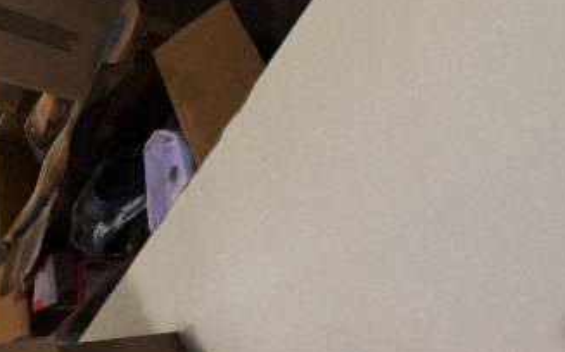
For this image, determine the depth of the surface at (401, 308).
383 mm
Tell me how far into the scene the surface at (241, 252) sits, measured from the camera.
504 mm
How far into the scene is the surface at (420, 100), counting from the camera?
388 mm
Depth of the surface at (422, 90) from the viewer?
388 mm
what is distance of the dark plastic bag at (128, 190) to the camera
1257 mm
